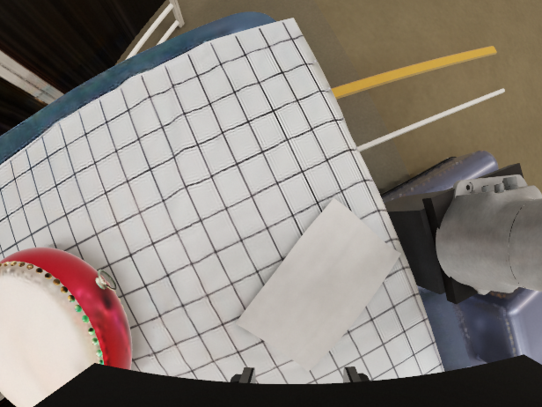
What's the range from the camera to the thin rectangular sheet at pixel (303, 325)? Use meters. Return JSON. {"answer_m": 0.441}
What's the range from the camera to the spot at pixel (130, 267)? Use meters. Return JSON. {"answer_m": 0.431}
What's the range from the camera to the spot at pixel (150, 80)? Use meters. Return JSON. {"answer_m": 0.442}
What's the range from the camera to the spot at pixel (189, 351)? Use meters. Return JSON. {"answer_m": 0.431}
What's the range from the camera to the spot at pixel (120, 178)? Use meters. Return JSON. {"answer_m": 0.435}
